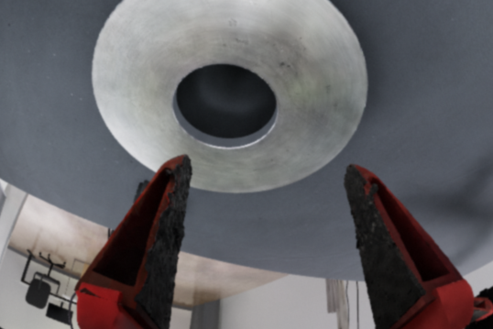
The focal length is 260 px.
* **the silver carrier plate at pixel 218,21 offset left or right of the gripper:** 2 centimeters to the left.
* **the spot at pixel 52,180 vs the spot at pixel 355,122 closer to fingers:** The spot at pixel 355,122.
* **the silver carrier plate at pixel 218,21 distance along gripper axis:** 2 centimeters.
